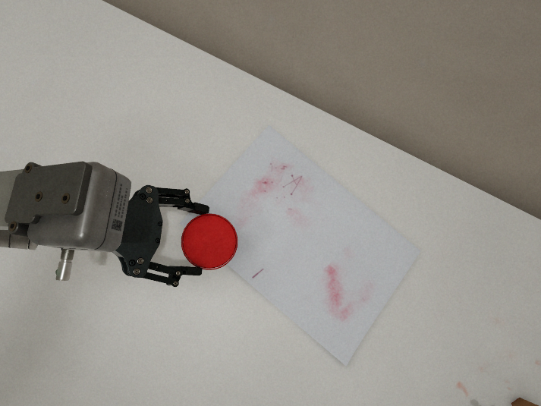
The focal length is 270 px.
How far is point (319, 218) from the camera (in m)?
0.397
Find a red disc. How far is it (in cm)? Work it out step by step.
Position in the image: (209, 242)
Edge pixels: (181, 241), (237, 241)
Apparent size = 237 − 181 = 56 px
Physical size ≈ 6.4 cm
Depth = focal length × physical size / apparent size = 270 × 6.4 / 56 = 30.9 cm
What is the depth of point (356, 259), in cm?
39.3
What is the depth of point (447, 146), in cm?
40.3
